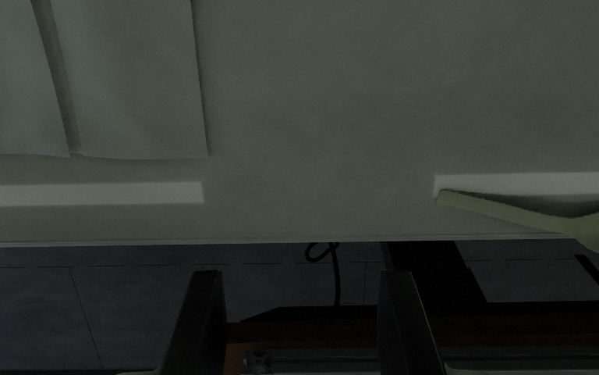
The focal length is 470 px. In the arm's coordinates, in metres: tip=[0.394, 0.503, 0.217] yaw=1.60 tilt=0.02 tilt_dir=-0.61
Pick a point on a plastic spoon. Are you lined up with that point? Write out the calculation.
Plastic spoon: pixel (575, 225)
Spot straight below the gripper: (304, 80)
Error right in the image ≈ 0.184 m
Error up in the image ≈ -0.096 m
Image right, in the arm's axes = (cos(yaw), sin(yaw)) = (cos(1.60), sin(1.60)) = (-0.029, 1.000)
Image up, in the arm's axes = (-sin(yaw), cos(yaw)) = (-1.000, -0.029)
Move = error right × image right + error up × image up = 0.184 × (-0.029, 1.000) + (-0.096) × (-1.000, -0.029) = (0.091, 0.187) m
Goal = tip + move = (0.394, 0.503) + (0.091, 0.187) = (0.485, 0.690) m
Length of the move = √(0.091² + 0.187²) = 0.208 m
Lined up (within 0.02 m)? 0.208 ≥ 0.02, so no
